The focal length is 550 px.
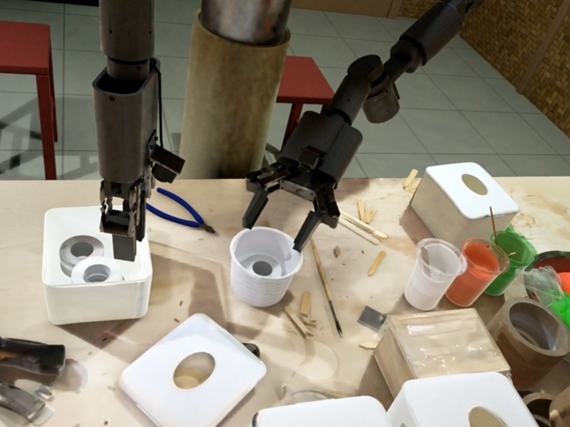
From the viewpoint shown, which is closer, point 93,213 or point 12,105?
point 93,213

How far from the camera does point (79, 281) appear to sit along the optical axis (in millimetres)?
634

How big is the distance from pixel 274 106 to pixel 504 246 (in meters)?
0.44

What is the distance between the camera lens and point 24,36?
172.1cm

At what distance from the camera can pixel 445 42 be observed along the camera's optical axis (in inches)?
36.57

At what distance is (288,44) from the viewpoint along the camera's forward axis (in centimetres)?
88.2

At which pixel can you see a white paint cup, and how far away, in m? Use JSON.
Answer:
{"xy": [443, 270], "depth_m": 0.798}

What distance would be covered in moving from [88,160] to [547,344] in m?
1.73

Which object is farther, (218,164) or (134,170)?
(218,164)

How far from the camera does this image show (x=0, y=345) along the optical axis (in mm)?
591

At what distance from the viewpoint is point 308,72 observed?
1.95m

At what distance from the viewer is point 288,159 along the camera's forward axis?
2.540 feet

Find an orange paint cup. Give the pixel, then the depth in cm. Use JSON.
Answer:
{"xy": [476, 274], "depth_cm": 76.4}

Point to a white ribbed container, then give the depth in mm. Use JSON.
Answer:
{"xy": [269, 295], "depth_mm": 716}

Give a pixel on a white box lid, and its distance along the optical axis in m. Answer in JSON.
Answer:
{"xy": [176, 410], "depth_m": 0.586}

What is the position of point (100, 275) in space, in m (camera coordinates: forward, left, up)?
(0.672, 0.225, -0.076)

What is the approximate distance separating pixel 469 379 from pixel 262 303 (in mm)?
299

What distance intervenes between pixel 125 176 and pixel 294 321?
314mm

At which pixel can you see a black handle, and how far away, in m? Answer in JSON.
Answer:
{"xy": [22, 356], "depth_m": 0.588}

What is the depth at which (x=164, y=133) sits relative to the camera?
227.0 cm

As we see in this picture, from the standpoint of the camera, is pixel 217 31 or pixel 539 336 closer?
pixel 539 336

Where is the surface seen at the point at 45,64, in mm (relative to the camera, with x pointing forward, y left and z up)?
(1622, 702, 437)
